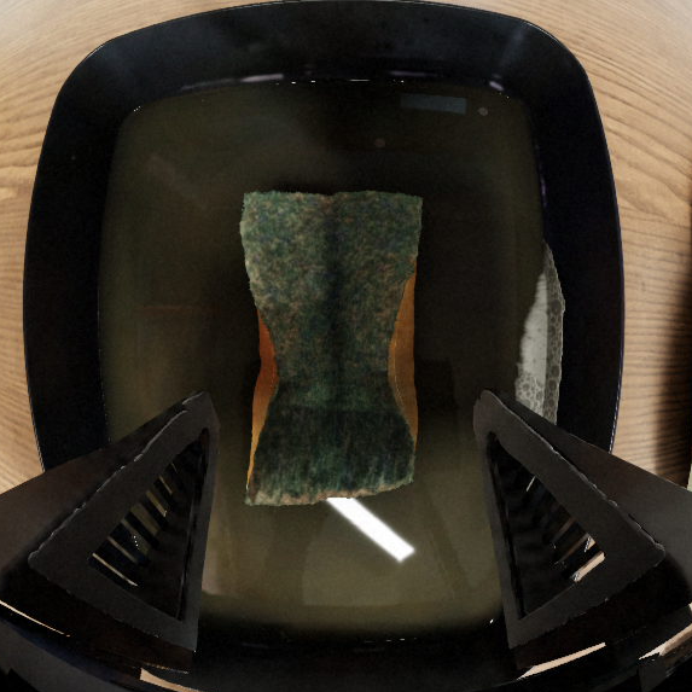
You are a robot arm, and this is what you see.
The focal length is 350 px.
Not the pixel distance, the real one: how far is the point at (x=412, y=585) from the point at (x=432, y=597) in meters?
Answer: 0.014 meters
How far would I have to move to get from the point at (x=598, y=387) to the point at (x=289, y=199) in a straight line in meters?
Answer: 0.107 meters
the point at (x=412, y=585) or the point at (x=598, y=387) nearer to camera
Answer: the point at (x=598, y=387)
